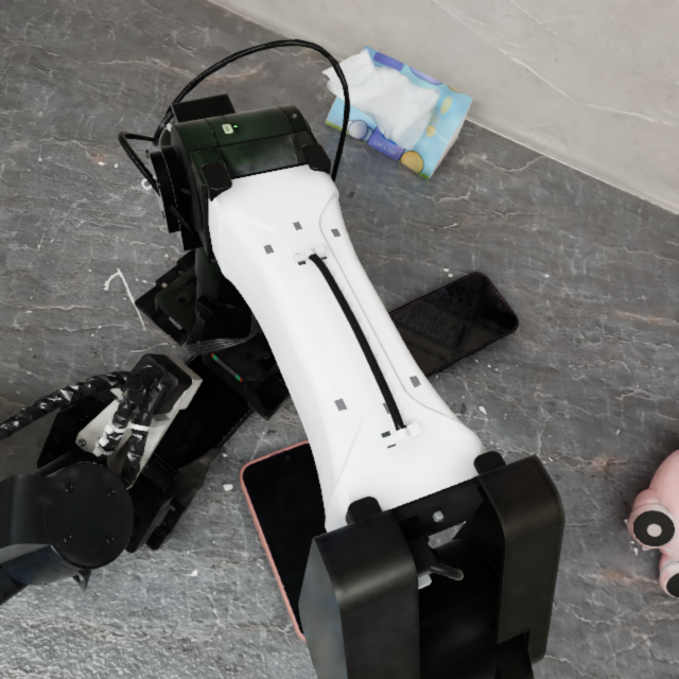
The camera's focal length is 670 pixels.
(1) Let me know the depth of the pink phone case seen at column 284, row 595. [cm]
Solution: 52.1cm
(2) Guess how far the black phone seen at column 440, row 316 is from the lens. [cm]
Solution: 65.4cm
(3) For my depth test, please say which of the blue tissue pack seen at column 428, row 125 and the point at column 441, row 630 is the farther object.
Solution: the blue tissue pack seen at column 428, row 125
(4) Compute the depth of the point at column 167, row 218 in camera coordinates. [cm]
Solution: 36.0cm
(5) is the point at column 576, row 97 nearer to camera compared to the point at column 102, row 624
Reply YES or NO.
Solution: NO
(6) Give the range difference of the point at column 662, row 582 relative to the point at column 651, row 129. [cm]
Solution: -17.7cm
